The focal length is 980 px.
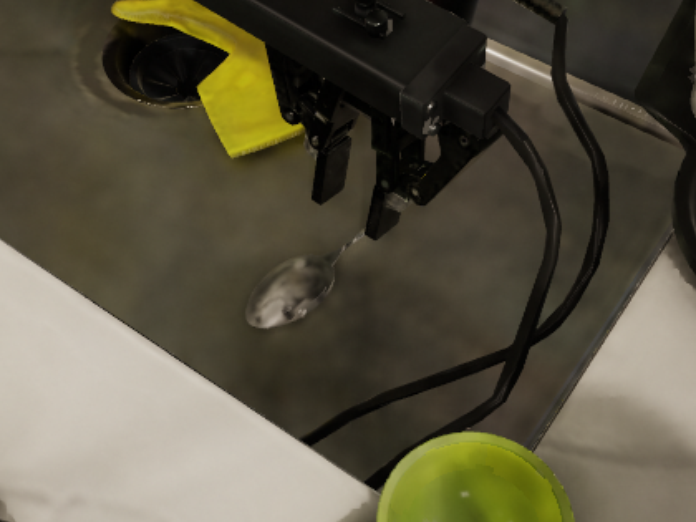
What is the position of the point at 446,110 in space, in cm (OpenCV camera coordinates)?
(3.4, -5.3, 35.5)

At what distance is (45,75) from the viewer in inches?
25.64

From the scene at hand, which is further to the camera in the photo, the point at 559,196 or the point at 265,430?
the point at 559,196

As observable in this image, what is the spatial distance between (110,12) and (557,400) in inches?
16.18

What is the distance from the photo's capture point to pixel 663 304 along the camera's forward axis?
0.27m

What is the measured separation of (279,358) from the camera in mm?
527

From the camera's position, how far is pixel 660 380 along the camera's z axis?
25.6 centimetres

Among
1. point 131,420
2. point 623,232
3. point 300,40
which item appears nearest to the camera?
point 131,420

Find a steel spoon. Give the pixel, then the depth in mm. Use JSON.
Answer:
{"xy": [309, 274], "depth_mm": 548}

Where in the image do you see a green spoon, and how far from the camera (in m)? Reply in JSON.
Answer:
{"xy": [444, 502], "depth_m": 0.227}

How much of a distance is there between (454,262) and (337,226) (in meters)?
0.07

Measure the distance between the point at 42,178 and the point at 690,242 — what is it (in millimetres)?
435

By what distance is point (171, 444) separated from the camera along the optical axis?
237 millimetres

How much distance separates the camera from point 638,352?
0.854 feet

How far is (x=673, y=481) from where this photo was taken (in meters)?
0.24

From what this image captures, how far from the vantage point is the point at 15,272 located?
265 millimetres

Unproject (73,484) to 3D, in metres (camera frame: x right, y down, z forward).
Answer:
(-0.066, 0.054, 0.229)

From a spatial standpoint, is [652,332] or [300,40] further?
[300,40]

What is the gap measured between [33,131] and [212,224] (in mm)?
142
